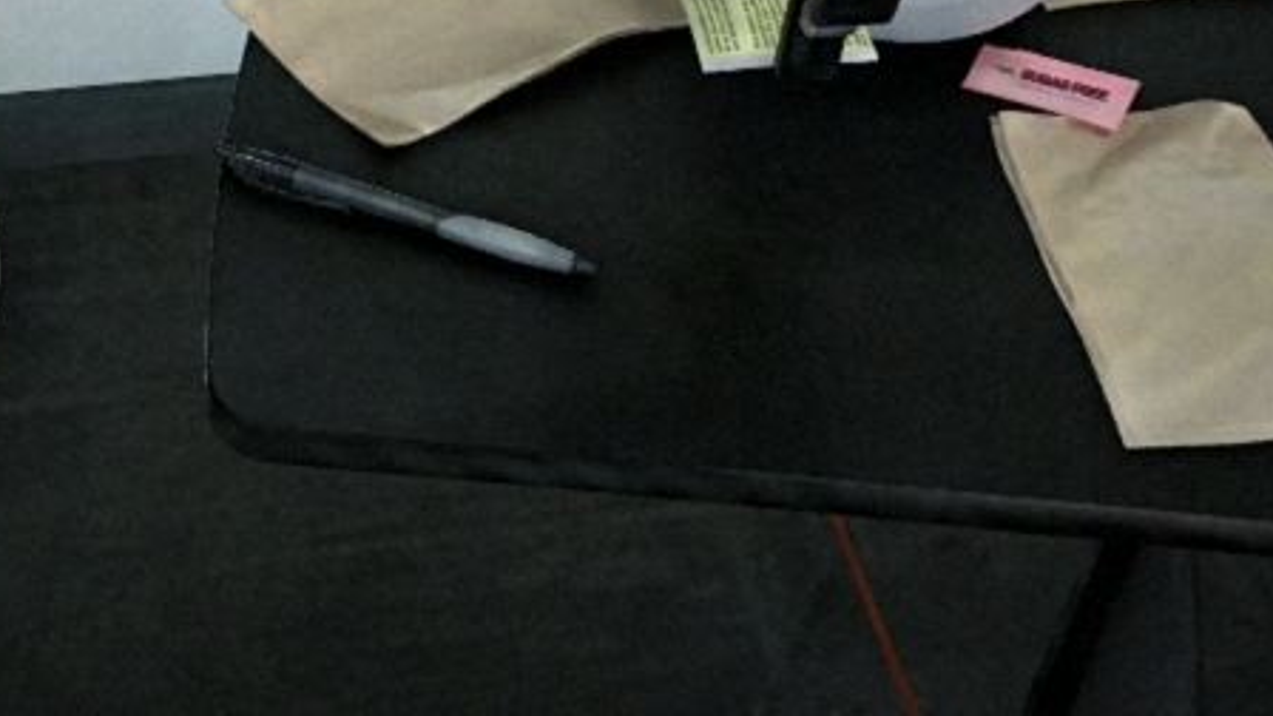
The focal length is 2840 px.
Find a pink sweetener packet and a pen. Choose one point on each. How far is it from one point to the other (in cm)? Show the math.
Pink sweetener packet: at (1047, 89), depth ≈ 108.8 cm
Pen: at (439, 220), depth ≈ 101.1 cm
Difference in the image plane ≈ 24.0 cm
Depth difference = 108.8 − 101.1 = 7.7 cm
Total distance = √(difference in the image plane² + depth difference²) = √(24.0² + 7.7²) = 25.2 cm
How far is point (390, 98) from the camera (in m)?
1.066
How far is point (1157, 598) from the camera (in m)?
1.443
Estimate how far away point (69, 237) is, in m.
2.342
